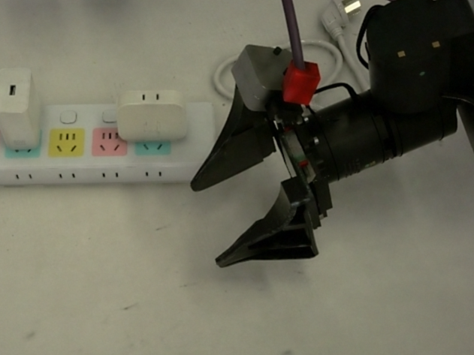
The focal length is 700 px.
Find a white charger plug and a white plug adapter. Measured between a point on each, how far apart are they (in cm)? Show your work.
White charger plug: pixel (14, 94), depth ≈ 64.3 cm
White plug adapter: pixel (149, 124), depth ≈ 65.6 cm
Offset across the image ≈ 12.7 cm
Depth offset = 65.6 − 64.3 = 1.3 cm
Straight-line distance = √(offset across the image² + depth offset²) = √(12.7² + 1.3²) = 12.8 cm
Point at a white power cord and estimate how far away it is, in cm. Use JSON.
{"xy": [330, 16], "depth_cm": 77.3}
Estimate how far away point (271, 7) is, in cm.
80.9
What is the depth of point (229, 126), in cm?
57.1
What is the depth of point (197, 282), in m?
0.64
